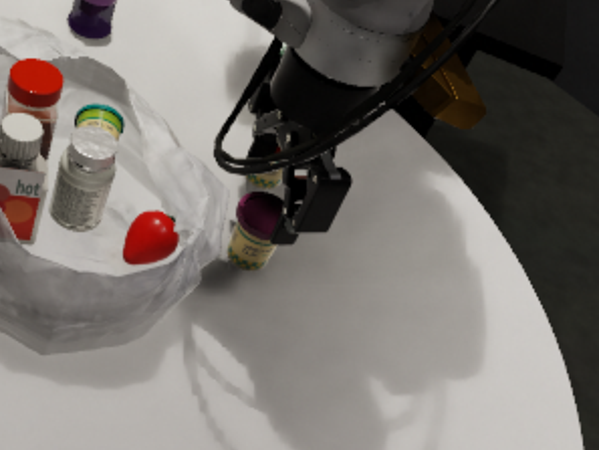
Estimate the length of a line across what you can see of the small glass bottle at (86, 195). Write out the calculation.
Real span ≈ 4.4 cm
Edge pixels: (54, 186), (106, 201)
Apparent span = √((106 − 54)² + (201 − 186)²) = 54 px
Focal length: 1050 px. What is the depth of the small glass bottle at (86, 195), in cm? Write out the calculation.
Distance = focal length × real span ÷ apparent span = 1050 × 4.4 ÷ 54 = 85.6 cm
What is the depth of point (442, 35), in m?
0.681
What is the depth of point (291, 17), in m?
0.717
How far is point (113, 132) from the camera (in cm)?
92.7
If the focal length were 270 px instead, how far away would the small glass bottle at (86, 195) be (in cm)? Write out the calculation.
Distance = focal length × real span ÷ apparent span = 270 × 4.4 ÷ 54 = 22.0 cm
